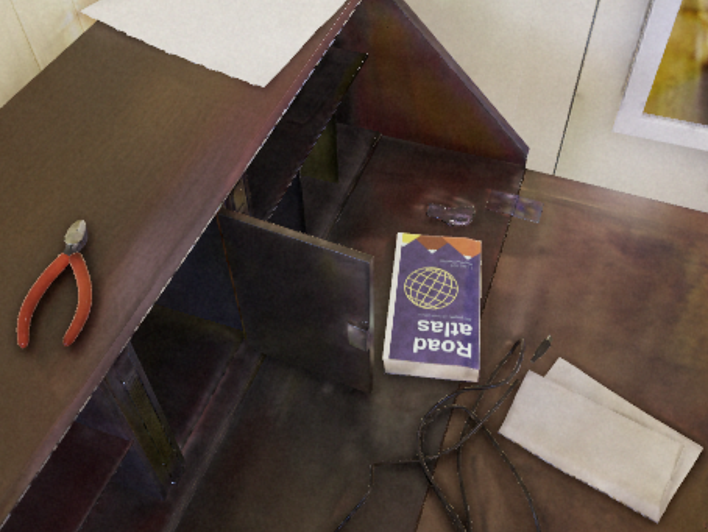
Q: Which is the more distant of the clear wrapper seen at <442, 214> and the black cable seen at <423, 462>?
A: the clear wrapper
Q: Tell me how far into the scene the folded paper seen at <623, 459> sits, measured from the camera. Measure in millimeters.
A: roughly 722 mm
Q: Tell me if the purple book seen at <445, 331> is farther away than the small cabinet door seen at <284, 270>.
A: yes
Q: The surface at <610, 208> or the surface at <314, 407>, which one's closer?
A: the surface at <314, 407>
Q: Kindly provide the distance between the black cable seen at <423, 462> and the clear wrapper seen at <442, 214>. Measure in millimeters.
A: roughly 360 mm
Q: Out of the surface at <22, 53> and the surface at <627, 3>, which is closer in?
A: the surface at <22, 53>
